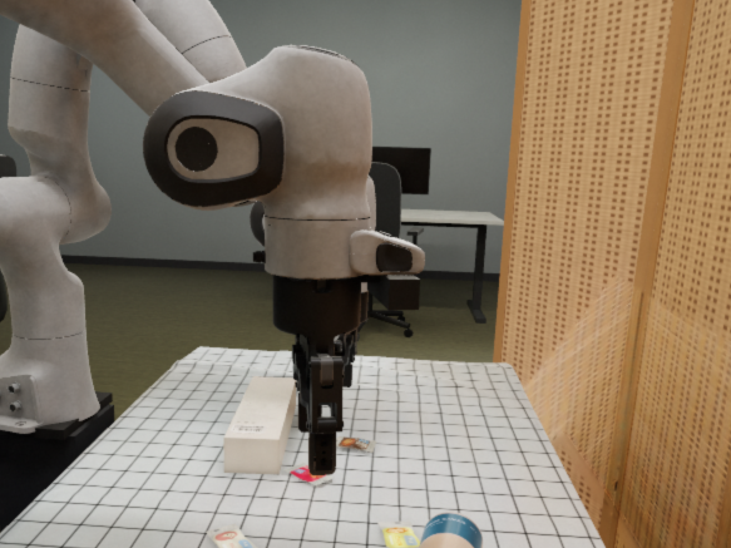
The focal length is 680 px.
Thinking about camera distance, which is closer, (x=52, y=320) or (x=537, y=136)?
(x=52, y=320)

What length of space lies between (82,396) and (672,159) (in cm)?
120.2

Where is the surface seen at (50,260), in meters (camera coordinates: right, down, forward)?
(-0.475, -0.021, 1.012)

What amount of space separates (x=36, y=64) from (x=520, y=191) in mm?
1253

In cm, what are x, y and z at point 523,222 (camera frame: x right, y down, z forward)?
(42.3, -13.7, 184.0)

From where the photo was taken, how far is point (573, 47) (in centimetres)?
165.6

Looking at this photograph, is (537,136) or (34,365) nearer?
(34,365)

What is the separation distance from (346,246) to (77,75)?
0.664m

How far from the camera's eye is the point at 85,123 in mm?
1031

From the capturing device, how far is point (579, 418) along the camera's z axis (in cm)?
167.8

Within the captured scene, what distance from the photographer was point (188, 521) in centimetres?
81.3

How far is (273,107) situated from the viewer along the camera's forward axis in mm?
515

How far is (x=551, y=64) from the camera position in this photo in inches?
67.93

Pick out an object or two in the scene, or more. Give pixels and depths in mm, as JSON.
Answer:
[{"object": "long white box", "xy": [255, 430], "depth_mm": 957}, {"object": "yellow candy packet", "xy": [395, 534], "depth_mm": 790}]

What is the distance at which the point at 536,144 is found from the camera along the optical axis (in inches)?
70.28

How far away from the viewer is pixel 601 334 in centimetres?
160.8

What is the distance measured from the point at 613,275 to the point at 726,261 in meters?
0.450

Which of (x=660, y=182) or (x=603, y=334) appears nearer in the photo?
(x=660, y=182)
